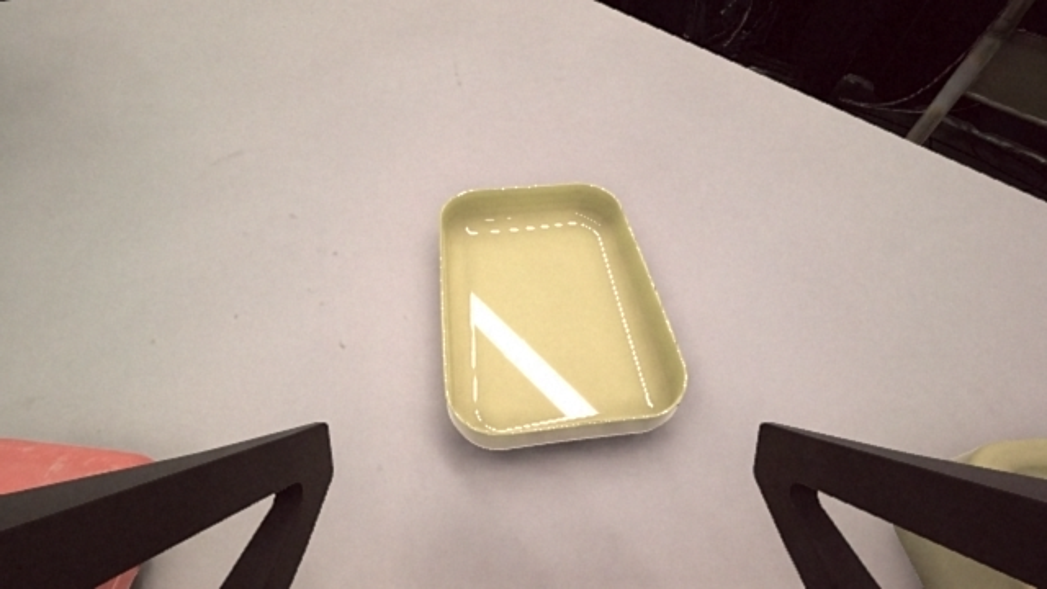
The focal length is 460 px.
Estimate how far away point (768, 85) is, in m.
0.332
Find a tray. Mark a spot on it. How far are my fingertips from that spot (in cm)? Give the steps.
Where the fingertips would meet: at (543, 447), depth ≈ 10.9 cm
Tray: at (591, 365), depth ≈ 18.2 cm
Forward = object depth - fingertip depth = 18.2 - 10.9 = 7.3 cm
Right of the fingertips ≈ 2.2 cm
Down from the fingertips ≈ -0.8 cm
Straight-line distance = sqrt(forward^2 + right^2 + down^2) = sqrt(7.3^2 + 2.2^2 + (-0.8)^2) = 7.7 cm
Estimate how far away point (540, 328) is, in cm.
19.3
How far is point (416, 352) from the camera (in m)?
0.186
